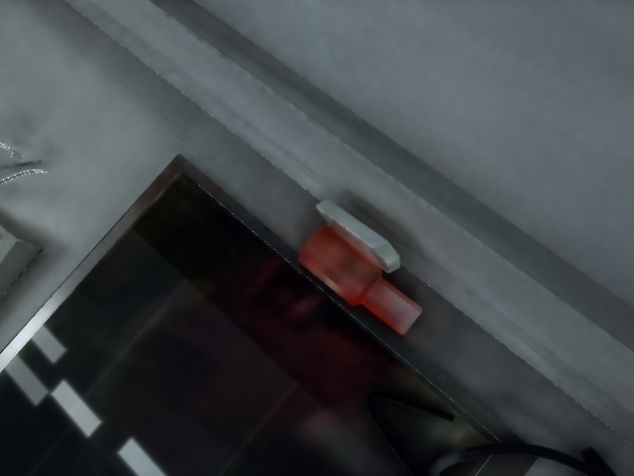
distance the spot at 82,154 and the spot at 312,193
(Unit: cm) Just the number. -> 18.8
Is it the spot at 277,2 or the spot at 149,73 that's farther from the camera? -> spot at 149,73
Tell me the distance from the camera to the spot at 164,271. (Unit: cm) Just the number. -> 34.5
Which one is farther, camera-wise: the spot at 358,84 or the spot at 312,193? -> spot at 312,193
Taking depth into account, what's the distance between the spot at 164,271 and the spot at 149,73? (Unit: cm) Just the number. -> 16.5
